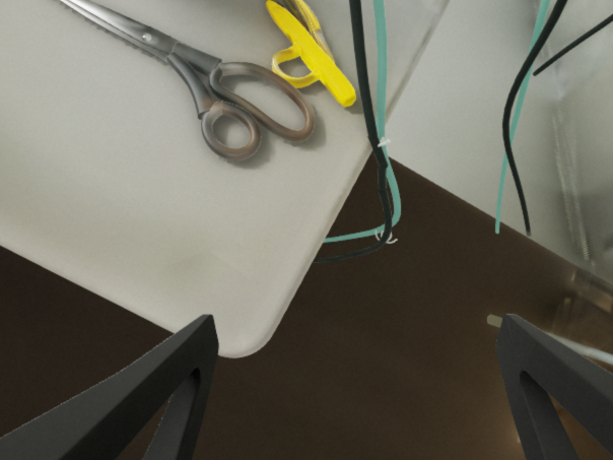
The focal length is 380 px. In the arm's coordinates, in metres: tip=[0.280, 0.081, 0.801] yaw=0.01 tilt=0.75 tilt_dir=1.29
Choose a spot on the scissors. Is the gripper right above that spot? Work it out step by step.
Scissors: at (130, 27)
Spot straight below the gripper: (255, 304)
Offset right in the picture ≈ -0.127 m
Offset up in the picture ≈ 0.206 m
Picture right, in the arm's axes = (cos(yaw), sin(yaw)) = (cos(0.01), sin(0.01)) = (1.000, 0.010)
Picture up, in the arm's axes = (-sin(yaw), cos(yaw)) = (-0.010, 1.000)
Move = offset right * picture right + offset up * picture up = -0.127 * (1.000, 0.010) + 0.206 * (-0.010, 1.000) = (-0.129, 0.205) m
Goal = tip + move = (0.280, 0.081) + (-0.129, 0.205) = (0.151, 0.286) m
Distance to move = sqrt((-0.129)^2 + 0.205^2) = 0.242 m
Lined up (within 0.02 m)? 0.242 >= 0.02, so no
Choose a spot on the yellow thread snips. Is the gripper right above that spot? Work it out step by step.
Yellow thread snips: at (317, 57)
Spot straight below the gripper: (255, 304)
Offset right in the picture ≈ 0.015 m
Offset up in the picture ≈ 0.202 m
Picture right, in the arm's axes = (cos(yaw), sin(yaw)) = (cos(0.01), sin(0.01)) = (1.000, 0.010)
Picture up, in the arm's axes = (-sin(yaw), cos(yaw)) = (-0.010, 1.000)
Move = offset right * picture right + offset up * picture up = 0.015 * (1.000, 0.010) + 0.202 * (-0.010, 1.000) = (0.013, 0.202) m
Goal = tip + move = (0.280, 0.081) + (0.013, 0.202) = (0.293, 0.283) m
Distance to move = sqrt(0.013^2 + 0.202^2) = 0.202 m
Lined up (within 0.02 m)? 0.202 >= 0.02, so no
